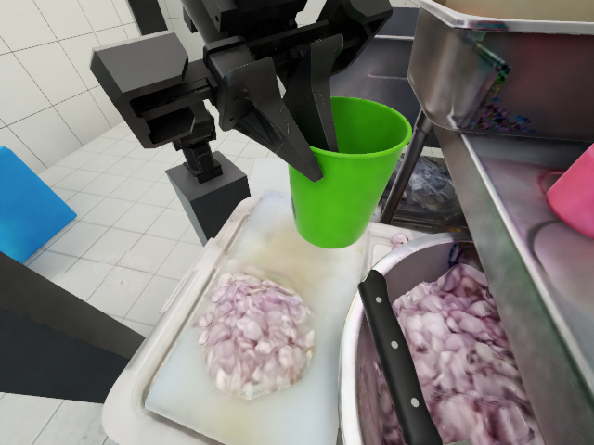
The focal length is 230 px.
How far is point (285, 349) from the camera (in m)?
0.27
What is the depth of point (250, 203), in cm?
47.1
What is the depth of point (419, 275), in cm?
25.9
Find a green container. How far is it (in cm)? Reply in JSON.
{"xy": [350, 177], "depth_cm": 16.0}
